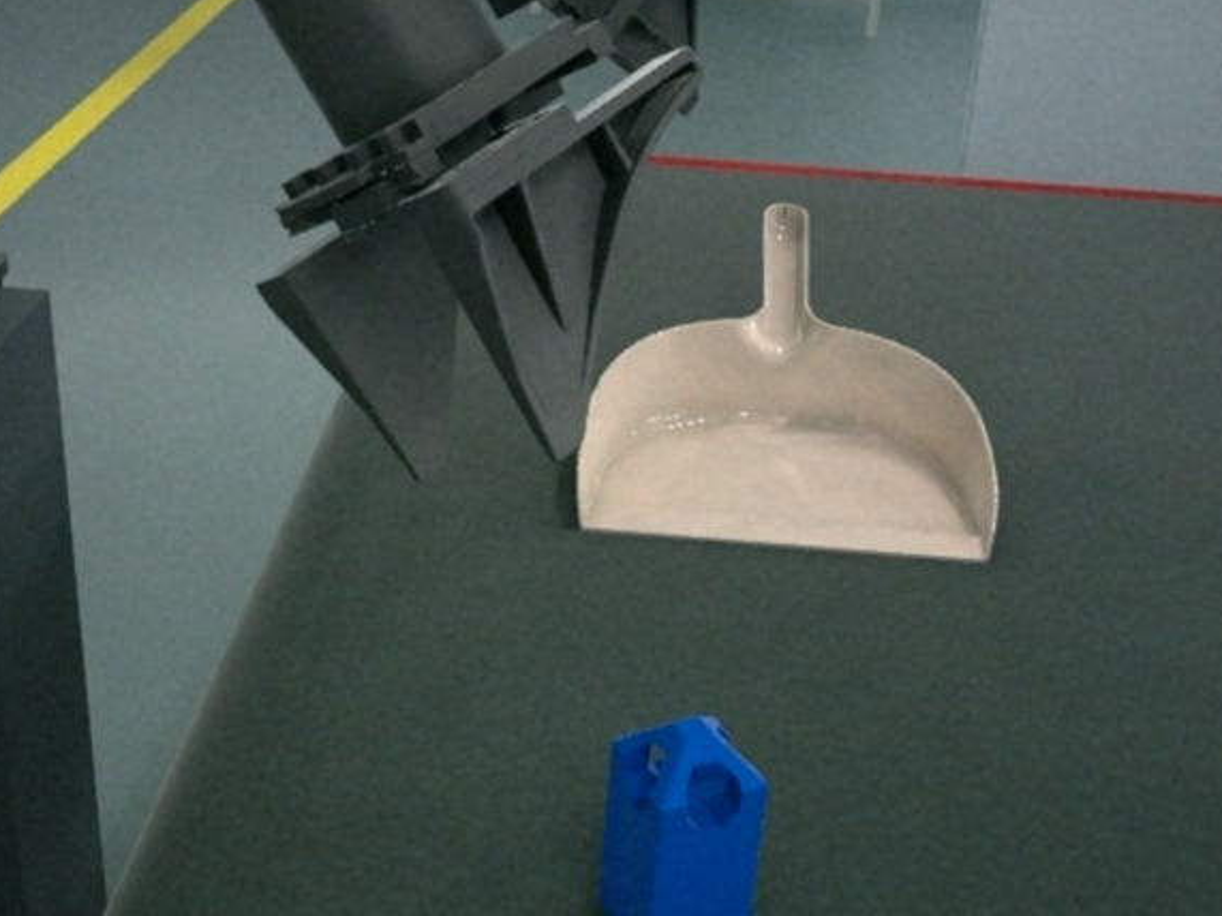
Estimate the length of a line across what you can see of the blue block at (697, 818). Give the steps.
Physical size ≈ 6.2 cm
Edge pixels: (605, 811), (761, 824)
Apparent size = √((761 - 605)² + (824 - 811)²) = 157 px
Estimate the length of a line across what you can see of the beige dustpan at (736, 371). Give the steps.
Physical size ≈ 20.7 cm
Edge pixels: (612, 362), (962, 390)
Apparent size = √((962 - 612)² + (390 - 362)²) = 351 px
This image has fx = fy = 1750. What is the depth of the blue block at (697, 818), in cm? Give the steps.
Depth = focal length · physical size / apparent size = 1750 · 6.2 / 157 = 69.1 cm
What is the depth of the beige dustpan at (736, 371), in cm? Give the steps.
Depth = focal length · physical size / apparent size = 1750 · 20.7 / 351 = 103.2 cm
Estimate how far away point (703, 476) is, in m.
1.02
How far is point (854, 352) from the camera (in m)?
1.06
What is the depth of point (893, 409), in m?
1.06
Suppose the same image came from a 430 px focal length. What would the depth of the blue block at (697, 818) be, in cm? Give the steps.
Depth = focal length · physical size / apparent size = 430 · 6.2 / 157 = 17.0 cm
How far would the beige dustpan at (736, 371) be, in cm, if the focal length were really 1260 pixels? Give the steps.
Depth = focal length · physical size / apparent size = 1260 · 20.7 / 351 = 74.3 cm
